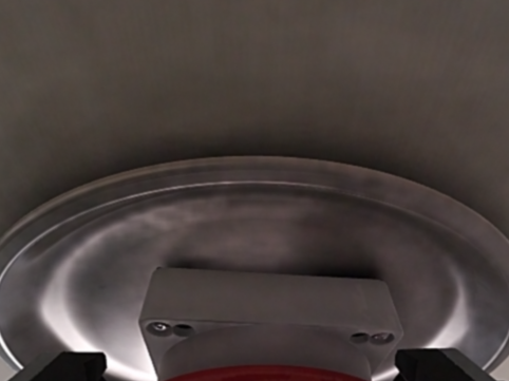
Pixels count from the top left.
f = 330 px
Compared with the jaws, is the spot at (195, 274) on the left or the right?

Easy: left.

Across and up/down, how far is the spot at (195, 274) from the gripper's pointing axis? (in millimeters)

You'd move 19 millimeters to the left and 21 millimeters up.

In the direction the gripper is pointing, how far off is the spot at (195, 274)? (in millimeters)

Approx. 23 millimeters.

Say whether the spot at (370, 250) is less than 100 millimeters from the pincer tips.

Yes.

